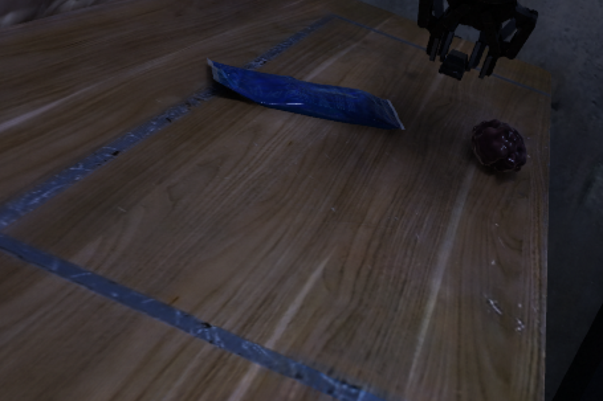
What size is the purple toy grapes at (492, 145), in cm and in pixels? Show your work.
Physical span ≈ 7.3 cm
Edge pixels: (471, 145), (524, 145)
Apparent span = 524 - 471 = 53 px
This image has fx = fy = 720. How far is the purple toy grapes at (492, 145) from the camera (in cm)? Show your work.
Depth = focal length * physical span / apparent span = 720 * 7.3 / 53 = 99.2 cm
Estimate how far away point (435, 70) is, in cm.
137.4
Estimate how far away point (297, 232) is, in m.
0.698
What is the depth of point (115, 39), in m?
1.006
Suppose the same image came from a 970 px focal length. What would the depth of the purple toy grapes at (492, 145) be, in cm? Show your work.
Depth = focal length * physical span / apparent span = 970 * 7.3 / 53 = 133.6 cm
